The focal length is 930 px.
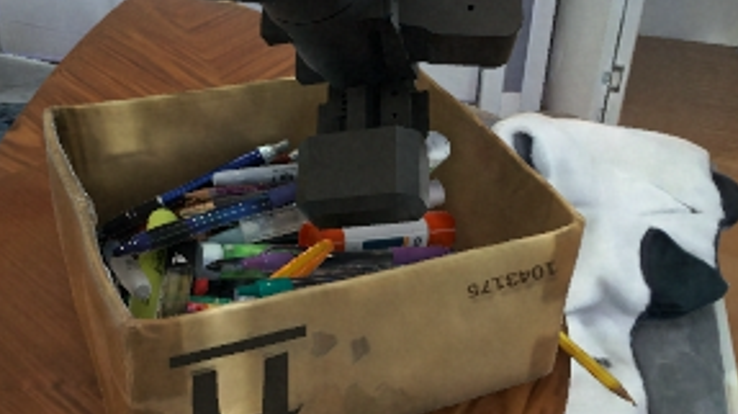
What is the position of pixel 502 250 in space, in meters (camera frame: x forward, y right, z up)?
(0.441, 0.064, -0.021)

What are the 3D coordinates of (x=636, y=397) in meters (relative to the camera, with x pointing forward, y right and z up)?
(1.138, 0.332, -0.236)

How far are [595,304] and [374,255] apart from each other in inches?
31.49

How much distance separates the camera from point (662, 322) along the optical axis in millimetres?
1296

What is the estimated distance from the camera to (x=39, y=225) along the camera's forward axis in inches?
24.12

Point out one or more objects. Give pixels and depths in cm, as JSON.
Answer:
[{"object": "blue pen", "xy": [243, 209], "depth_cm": 53.9}, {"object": "brown box", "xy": [415, 330], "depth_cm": 44.6}]

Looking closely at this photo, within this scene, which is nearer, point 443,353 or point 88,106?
point 443,353

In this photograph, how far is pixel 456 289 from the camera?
442mm

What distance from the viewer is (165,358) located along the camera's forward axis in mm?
394

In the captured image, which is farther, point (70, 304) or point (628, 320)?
point (628, 320)

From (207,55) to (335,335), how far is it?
1.535 ft

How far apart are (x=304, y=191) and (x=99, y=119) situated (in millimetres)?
165

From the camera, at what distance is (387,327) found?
438mm

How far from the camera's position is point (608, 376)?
0.51 meters

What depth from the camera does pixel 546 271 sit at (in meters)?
0.46

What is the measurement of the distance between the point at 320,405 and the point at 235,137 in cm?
20.5

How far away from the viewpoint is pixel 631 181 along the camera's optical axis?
58.68 inches

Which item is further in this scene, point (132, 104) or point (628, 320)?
point (628, 320)
